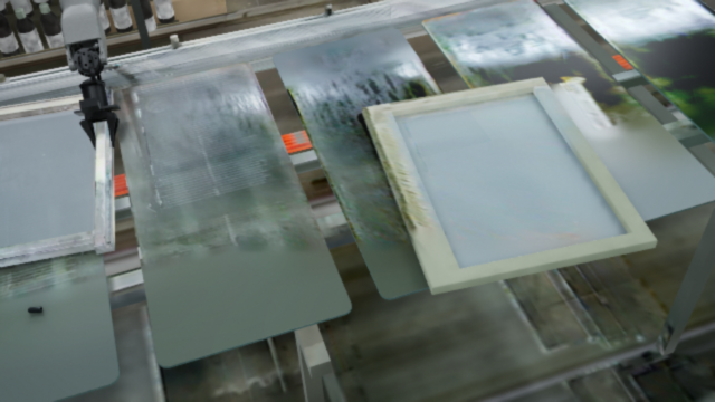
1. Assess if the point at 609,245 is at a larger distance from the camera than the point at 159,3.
No.
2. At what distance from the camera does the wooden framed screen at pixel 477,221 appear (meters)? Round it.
1.7
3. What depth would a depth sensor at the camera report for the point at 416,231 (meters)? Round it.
1.6
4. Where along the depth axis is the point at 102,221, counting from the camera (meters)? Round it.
1.7
